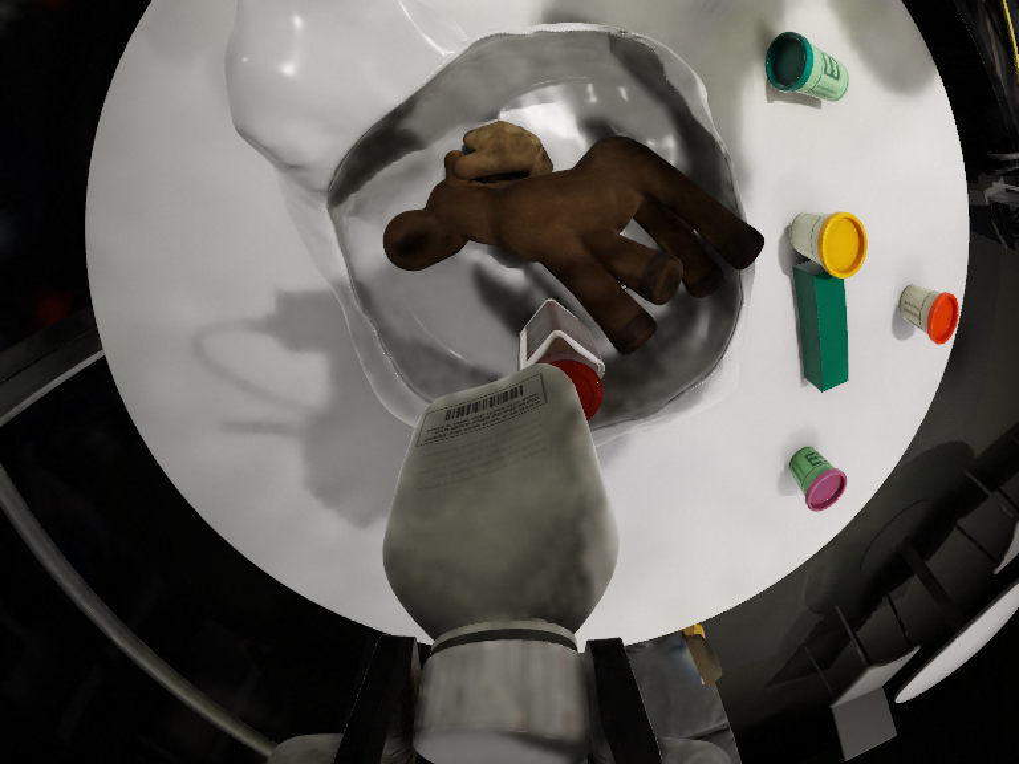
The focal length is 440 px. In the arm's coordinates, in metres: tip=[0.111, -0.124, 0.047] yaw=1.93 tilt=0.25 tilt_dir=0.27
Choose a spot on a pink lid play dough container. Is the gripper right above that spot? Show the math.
Pink lid play dough container: pixel (815, 466)
Where the gripper would land: (511, 437)
Error right in the picture ~ 0.299 m
Error up in the picture ~ -0.142 m
Picture right, in the arm's axes = (cos(yaw), sin(yaw)) = (cos(1.93), sin(1.93)) = (-0.352, 0.936)
Picture up, in the arm's axes = (-sin(yaw), cos(yaw)) = (-0.936, -0.352)
Move = error right * picture right + error up * picture up = 0.299 * (-0.352, 0.936) + (-0.142) * (-0.936, -0.352) = (0.028, 0.330) m
New position = tip + move = (0.111, -0.124) + (0.028, 0.330) = (0.139, 0.206) m
Distance to move = sqrt(0.028**2 + 0.330**2) = 0.331 m
Lined up (within 0.02 m)? 0.331 >= 0.02, so no
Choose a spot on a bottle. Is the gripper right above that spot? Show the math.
Bottle: pixel (487, 544)
Where the gripper would land: (511, 437)
Error right in the picture ~ -0.004 m
Error up in the picture ~ 0.022 m (measured parallel to the ground, though from here the point appears below the landing spot)
Picture right, in the arm's axes = (cos(yaw), sin(yaw)) = (cos(1.93), sin(1.93)) = (-0.352, 0.936)
Picture up, in the arm's axes = (-sin(yaw), cos(yaw)) = (-0.936, -0.352)
Move = error right * picture right + error up * picture up = -0.004 * (-0.352, 0.936) + 0.022 * (-0.936, -0.352) = (-0.019, -0.011) m
New position = tip + move = (0.111, -0.124) + (-0.019, -0.011) = (0.092, -0.135) m
Distance to move = sqrt((-0.019)**2 + (-0.011)**2) = 0.022 m
Lined up (within 0.02 m)? 0.022 >= 0.02, so no
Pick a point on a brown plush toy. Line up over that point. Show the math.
Brown plush toy: pixel (593, 260)
Where the gripper would land: (511, 437)
Error right in the picture ~ 0.046 m
Error up in the picture ~ 0.045 m
Picture right, in the arm's axes = (cos(yaw), sin(yaw)) = (cos(1.93), sin(1.93)) = (-0.352, 0.936)
Picture up, in the arm's axes = (-sin(yaw), cos(yaw)) = (-0.936, -0.352)
Move = error right * picture right + error up * picture up = 0.046 * (-0.352, 0.936) + 0.045 * (-0.936, -0.352) = (-0.058, 0.027) m
New position = tip + move = (0.111, -0.124) + (-0.058, 0.027) = (0.053, -0.097) m
Distance to move = sqrt((-0.058)**2 + 0.027**2) = 0.064 m
Lined up before the move (within 0.02 m)? 0.064 >= 0.02, so no
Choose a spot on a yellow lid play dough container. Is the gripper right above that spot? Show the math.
Yellow lid play dough container: pixel (806, 234)
Where the gripper would land: (511, 437)
Error right in the picture ~ 0.224 m
Error up in the picture ~ 0.073 m
Picture right, in the arm's axes = (cos(yaw), sin(yaw)) = (cos(1.93), sin(1.93)) = (-0.352, 0.936)
Picture up, in the arm's axes = (-sin(yaw), cos(yaw)) = (-0.936, -0.352)
Move = error right * picture right + error up * picture up = 0.224 * (-0.352, 0.936) + 0.073 * (-0.936, -0.352) = (-0.147, 0.184) m
New position = tip + move = (0.111, -0.124) + (-0.147, 0.184) = (-0.036, 0.060) m
Distance to move = sqrt((-0.147)**2 + 0.184**2) = 0.236 m
Lined up (within 0.02 m)? 0.236 >= 0.02, so no
